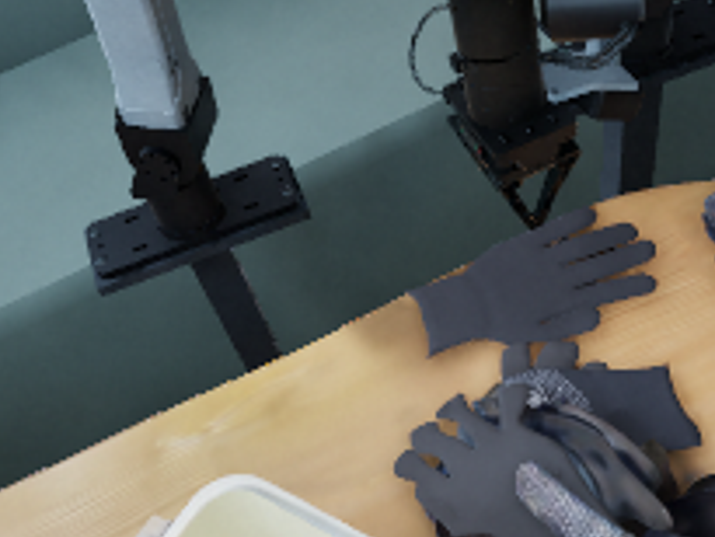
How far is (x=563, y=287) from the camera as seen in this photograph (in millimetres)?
779

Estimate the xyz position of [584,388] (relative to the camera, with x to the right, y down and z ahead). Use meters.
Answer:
(0.173, 0.092, 0.704)

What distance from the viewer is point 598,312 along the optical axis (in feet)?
2.478

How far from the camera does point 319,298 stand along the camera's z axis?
52.26 inches

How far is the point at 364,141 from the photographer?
119.3 cm

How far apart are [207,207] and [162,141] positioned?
10.5 centimetres

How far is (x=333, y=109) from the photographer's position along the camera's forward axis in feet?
4.042

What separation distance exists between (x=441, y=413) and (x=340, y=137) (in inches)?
22.33

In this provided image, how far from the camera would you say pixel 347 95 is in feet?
4.080

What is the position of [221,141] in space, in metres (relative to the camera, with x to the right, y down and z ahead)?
(-0.173, -0.160, 1.235)

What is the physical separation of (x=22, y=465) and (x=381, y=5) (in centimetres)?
81.0

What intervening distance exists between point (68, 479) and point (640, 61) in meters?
0.639

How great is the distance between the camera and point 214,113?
0.826 m

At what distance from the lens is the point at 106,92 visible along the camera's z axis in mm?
1341
